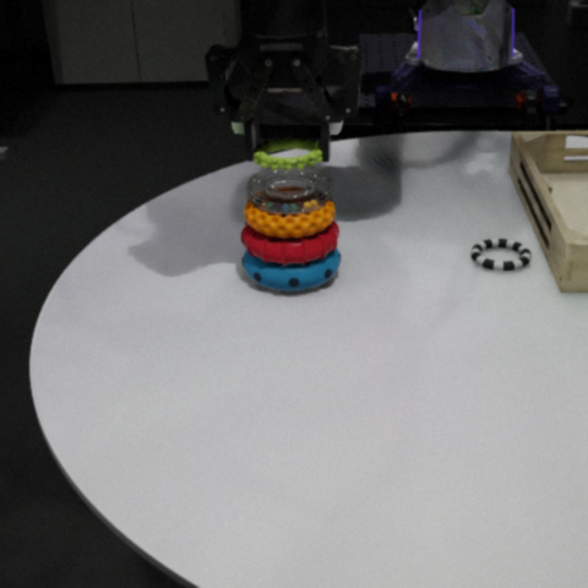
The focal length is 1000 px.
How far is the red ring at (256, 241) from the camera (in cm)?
96.8
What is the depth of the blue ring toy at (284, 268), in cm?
98.9
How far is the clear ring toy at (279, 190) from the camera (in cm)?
94.3
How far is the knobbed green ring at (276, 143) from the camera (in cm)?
94.0
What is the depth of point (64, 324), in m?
0.930
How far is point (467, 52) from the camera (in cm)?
152.4
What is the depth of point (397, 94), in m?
1.495
